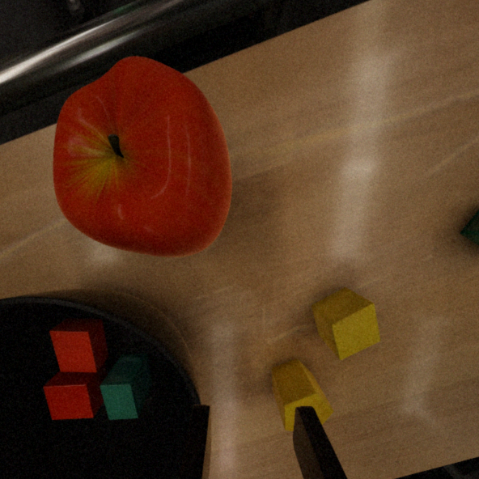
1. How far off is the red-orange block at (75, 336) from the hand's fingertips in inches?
roughly 5 inches
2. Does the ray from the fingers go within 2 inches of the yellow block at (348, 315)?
nope
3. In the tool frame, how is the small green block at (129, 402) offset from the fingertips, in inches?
left by 3 inches; down by 2 inches; forward by 2 inches
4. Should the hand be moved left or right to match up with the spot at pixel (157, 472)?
left
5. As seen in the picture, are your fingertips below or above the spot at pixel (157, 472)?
above
